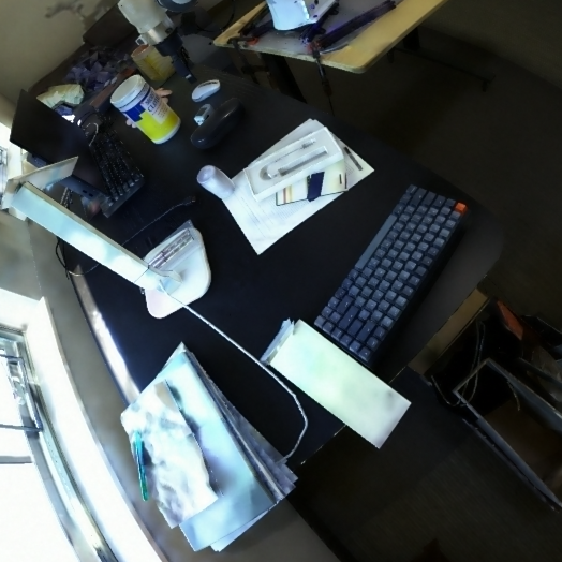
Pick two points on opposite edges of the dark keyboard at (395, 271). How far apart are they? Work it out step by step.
Actual size ≈ 12.4 cm
Edge pixels: (365, 250), (427, 294)
Size in pixels = √((427 − 365)² + (294 − 250)²) = 76 px
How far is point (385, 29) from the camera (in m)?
0.718
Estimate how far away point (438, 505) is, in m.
1.008
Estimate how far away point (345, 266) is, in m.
0.592
